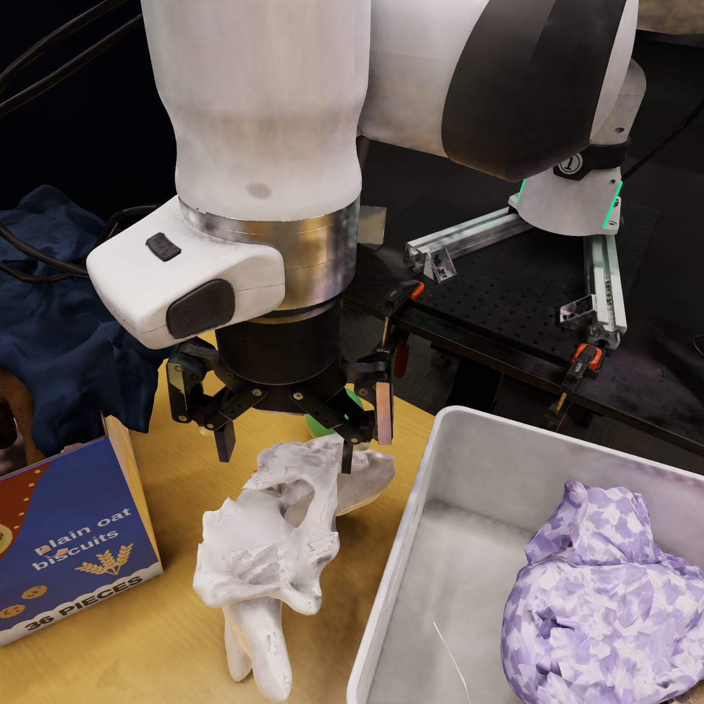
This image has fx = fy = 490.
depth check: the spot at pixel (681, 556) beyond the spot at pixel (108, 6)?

yes

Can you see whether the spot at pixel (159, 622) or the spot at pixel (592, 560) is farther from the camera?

the spot at pixel (159, 622)

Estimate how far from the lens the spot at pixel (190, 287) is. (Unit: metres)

~0.203 meters

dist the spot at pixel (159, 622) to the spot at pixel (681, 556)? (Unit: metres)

~0.534 meters

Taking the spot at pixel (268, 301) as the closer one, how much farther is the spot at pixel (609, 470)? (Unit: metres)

~0.250 meters

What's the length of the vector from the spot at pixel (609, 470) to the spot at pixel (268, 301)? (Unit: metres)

~0.405 meters

